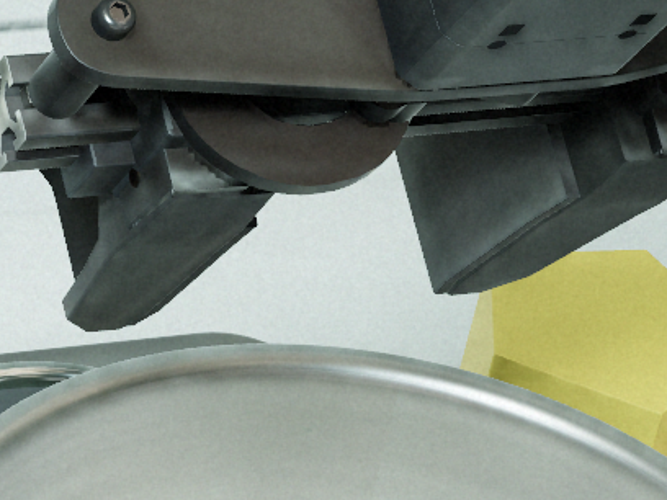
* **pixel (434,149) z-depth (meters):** 0.57
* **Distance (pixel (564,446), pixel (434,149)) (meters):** 0.07
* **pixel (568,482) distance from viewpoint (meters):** 0.63
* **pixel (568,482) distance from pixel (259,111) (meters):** 0.13
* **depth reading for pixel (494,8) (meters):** 0.49
